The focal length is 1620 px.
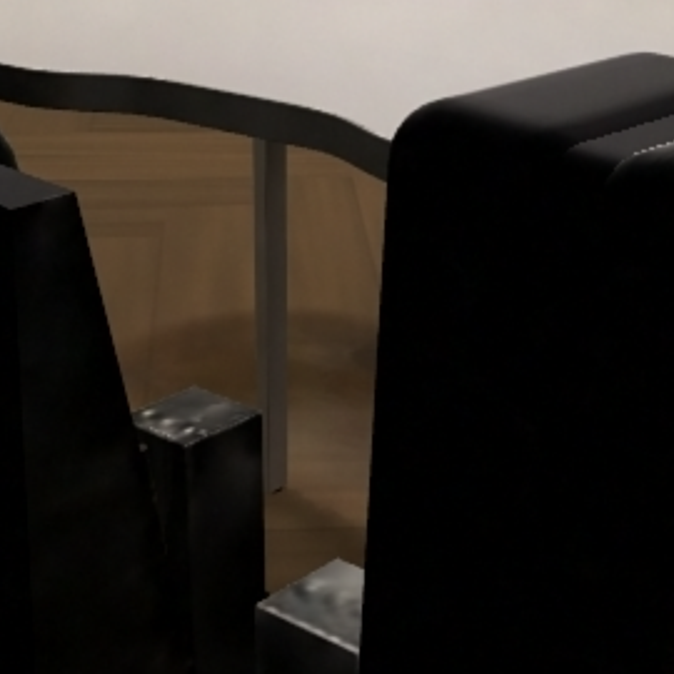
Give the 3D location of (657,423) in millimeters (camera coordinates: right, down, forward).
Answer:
(73, 20, 365)

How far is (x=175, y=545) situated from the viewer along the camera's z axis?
28.61 inches

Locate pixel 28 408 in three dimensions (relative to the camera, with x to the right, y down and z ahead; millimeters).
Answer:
(-99, 23, 522)

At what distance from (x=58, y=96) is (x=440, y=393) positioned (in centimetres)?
59.8

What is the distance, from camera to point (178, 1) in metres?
1.151

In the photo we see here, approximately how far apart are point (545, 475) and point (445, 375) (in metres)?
0.035

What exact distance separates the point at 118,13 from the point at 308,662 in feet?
2.009

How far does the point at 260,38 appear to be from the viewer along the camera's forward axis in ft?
3.398

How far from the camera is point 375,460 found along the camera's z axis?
1.396 feet

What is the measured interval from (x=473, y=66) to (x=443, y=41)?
0.239 ft

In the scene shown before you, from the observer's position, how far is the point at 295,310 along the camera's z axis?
2.603 metres

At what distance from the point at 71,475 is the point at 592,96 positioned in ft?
0.768

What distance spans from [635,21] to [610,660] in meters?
0.786

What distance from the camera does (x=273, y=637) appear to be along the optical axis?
62.6 cm

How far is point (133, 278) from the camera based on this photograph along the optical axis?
2.740 m

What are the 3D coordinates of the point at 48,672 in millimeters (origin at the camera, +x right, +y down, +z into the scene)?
(-102, 118, 567)

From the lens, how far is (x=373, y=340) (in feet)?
8.160

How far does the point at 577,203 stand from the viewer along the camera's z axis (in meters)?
0.364
